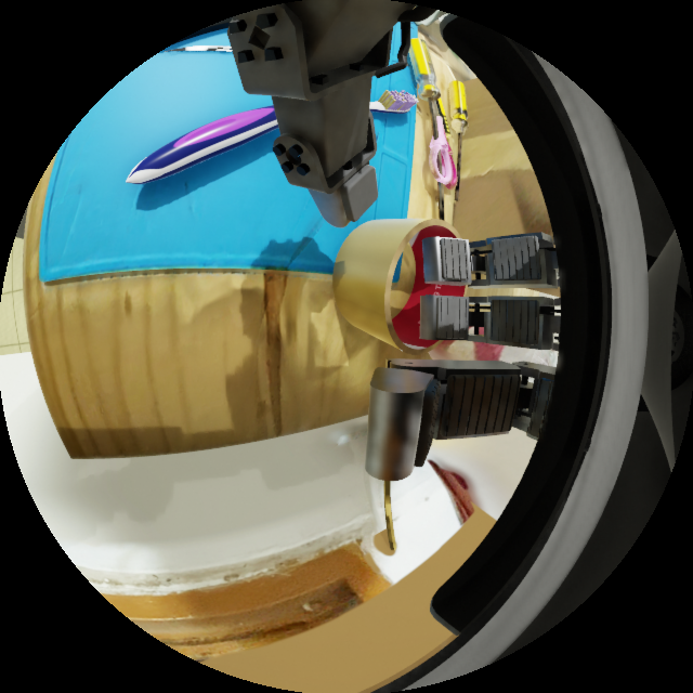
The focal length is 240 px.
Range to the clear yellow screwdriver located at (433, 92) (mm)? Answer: I'd say 108 mm.
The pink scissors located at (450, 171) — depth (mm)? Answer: 155 mm or so.
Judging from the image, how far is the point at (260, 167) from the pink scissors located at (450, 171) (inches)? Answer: About 6.2 in apart.
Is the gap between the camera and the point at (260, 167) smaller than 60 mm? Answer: Nope
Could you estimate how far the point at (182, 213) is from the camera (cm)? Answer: Estimated at 8.6 cm.
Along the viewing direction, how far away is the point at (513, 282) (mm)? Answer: Its depth is about 92 mm.
